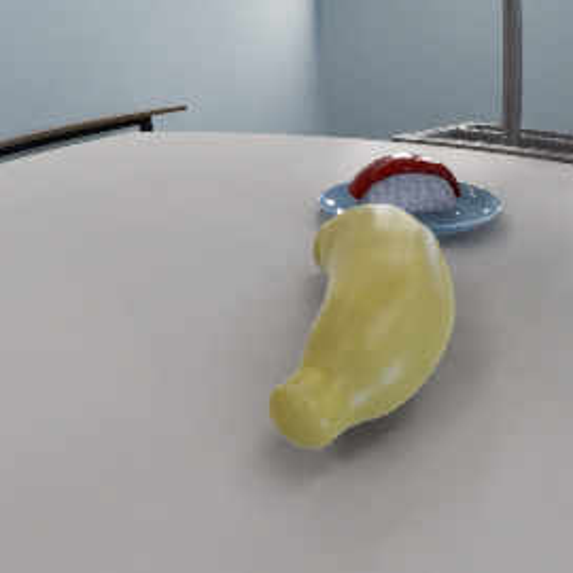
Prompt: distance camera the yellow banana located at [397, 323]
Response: around 77 mm

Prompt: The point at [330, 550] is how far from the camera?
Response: around 63 mm

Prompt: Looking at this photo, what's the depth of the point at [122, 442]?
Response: around 89 mm

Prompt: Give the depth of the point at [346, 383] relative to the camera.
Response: around 73 mm

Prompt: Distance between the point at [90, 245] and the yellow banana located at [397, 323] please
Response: around 182 mm

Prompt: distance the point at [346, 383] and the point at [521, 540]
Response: around 42 mm

